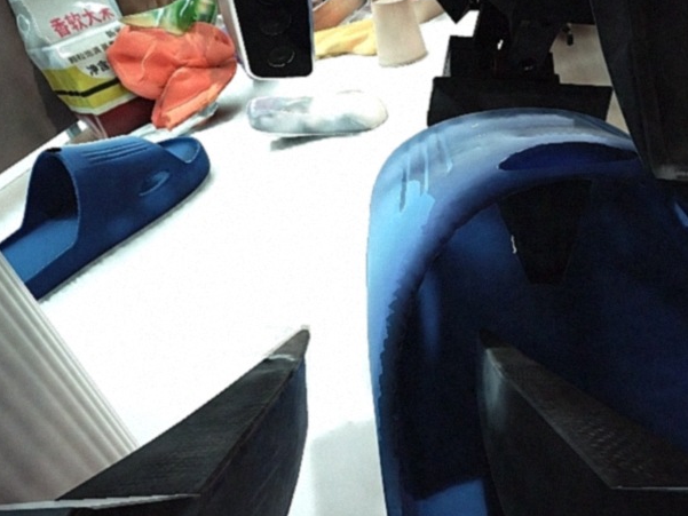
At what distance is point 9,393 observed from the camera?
0.14 m

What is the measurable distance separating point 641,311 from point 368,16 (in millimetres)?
995

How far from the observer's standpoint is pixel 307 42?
0.15 metres

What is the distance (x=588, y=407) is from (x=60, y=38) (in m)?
0.82

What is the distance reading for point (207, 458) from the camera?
66 mm

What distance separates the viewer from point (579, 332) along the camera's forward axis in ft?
0.46

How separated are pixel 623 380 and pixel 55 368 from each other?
17.0 centimetres

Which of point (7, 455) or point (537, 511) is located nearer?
point (537, 511)

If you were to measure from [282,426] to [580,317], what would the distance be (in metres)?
0.10

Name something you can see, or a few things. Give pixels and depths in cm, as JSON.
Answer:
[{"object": "rice bag", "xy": [50, 9], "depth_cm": 71.9}, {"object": "blue slipper", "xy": [132, 179], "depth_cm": 48.8}, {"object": "paper cup", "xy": [393, 33], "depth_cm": 67.5}, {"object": "coral cloth", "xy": [205, 62], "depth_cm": 70.2}]

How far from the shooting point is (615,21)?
8.3cm

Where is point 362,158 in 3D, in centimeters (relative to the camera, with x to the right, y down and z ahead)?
(1.9, -9.9, 49.8)

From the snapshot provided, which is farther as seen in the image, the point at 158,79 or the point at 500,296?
the point at 158,79

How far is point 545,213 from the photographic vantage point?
14.5 cm

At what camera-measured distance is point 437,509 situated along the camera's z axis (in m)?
0.11

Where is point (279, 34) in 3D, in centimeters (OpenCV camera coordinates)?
(-1.8, -6.5, 14.7)

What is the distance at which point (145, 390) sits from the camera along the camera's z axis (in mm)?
323

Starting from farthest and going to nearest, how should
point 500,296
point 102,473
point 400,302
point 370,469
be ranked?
point 370,469
point 500,296
point 400,302
point 102,473
